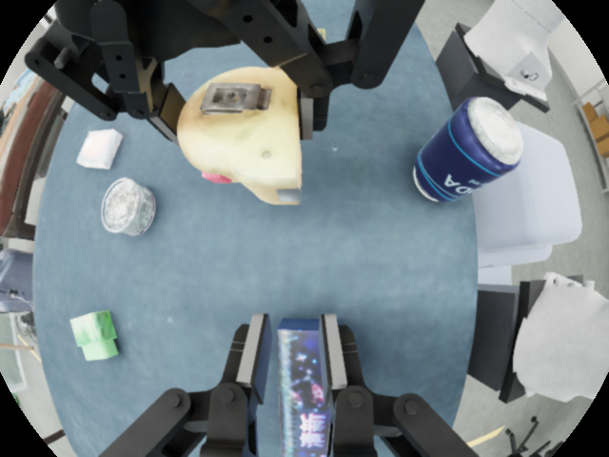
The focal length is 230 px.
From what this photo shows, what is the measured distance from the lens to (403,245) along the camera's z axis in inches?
8.40

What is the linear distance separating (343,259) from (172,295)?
7.02 inches

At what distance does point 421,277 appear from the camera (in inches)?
8.18

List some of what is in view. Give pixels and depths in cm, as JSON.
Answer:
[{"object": "round container", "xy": [147, 206], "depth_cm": 20.8}, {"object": "blue can", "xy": [481, 134], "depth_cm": 11.3}, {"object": "green hollow block", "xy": [94, 347], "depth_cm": 16.9}, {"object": "white small box", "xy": [107, 144], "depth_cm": 21.7}]

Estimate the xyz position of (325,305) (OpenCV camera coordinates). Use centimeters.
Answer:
(2.0, 7.1, 20.6)

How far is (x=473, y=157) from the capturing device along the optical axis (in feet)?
0.415

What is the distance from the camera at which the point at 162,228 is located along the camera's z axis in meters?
0.220

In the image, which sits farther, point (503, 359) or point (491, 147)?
point (503, 359)

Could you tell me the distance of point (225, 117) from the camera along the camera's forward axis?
94mm

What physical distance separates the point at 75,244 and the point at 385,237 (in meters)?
0.411

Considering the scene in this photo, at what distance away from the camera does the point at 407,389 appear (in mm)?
188

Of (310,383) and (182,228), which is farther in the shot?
(182,228)

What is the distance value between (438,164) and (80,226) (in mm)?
441

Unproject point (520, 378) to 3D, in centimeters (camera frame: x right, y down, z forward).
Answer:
(28.1, 19.6, 16.1)

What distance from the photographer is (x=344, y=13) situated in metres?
0.277

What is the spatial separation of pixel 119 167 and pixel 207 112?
0.250m

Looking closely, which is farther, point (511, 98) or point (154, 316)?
point (511, 98)

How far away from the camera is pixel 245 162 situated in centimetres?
9.0
